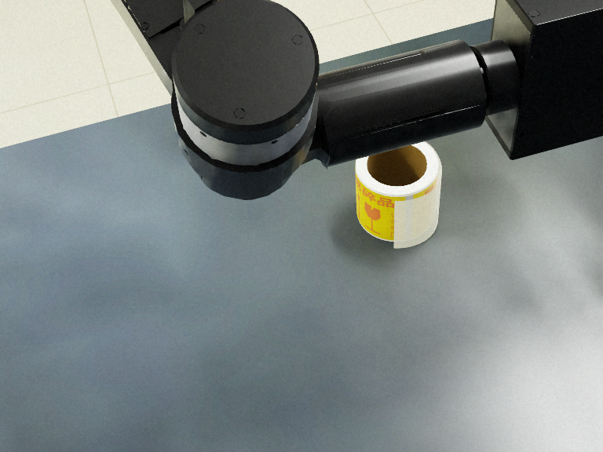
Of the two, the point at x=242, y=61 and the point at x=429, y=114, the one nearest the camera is the point at x=242, y=61.
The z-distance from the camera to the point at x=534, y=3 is 17 inches.
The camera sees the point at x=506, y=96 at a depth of 18 inches.
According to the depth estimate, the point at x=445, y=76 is 17 inches from the camera.
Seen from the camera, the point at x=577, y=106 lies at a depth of 18 inches.
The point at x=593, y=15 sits 17 inches from the camera.
